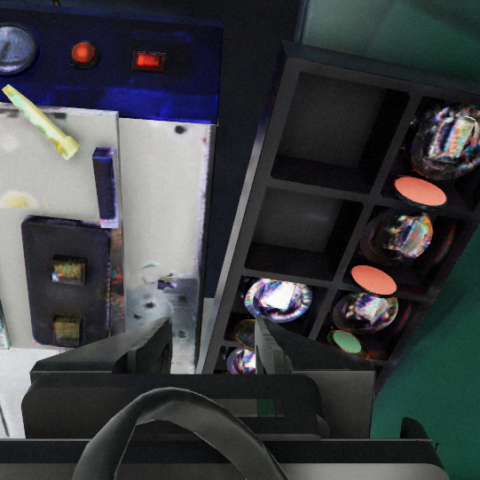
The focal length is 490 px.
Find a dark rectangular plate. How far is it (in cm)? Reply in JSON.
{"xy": [63, 317], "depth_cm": 39.5}
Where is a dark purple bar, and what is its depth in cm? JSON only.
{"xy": [111, 211], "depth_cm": 33.6}
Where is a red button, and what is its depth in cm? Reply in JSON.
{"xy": [87, 51], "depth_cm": 36.2}
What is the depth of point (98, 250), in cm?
36.0
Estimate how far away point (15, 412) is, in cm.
53.3
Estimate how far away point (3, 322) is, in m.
0.408
